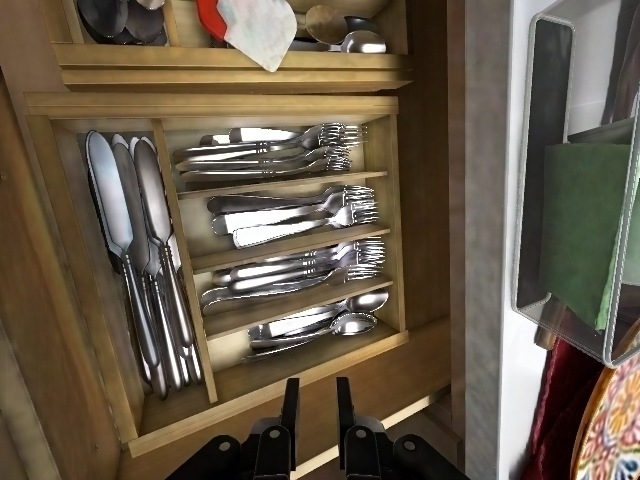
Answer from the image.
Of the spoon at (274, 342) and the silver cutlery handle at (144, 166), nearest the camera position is the silver cutlery handle.
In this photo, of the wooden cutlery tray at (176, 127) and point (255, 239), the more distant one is point (255, 239).
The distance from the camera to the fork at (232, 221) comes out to 32.0 centimeters.
